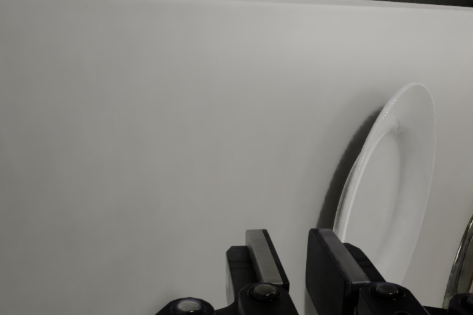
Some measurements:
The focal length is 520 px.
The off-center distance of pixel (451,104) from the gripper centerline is 236 mm to the right.
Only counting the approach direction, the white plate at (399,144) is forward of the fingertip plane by 225 mm.
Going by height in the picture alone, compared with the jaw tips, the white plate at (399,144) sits higher.
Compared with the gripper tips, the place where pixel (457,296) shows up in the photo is lower.
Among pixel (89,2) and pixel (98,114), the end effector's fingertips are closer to pixel (98,114).
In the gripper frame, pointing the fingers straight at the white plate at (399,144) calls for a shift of 131 mm to the right and 16 mm down.
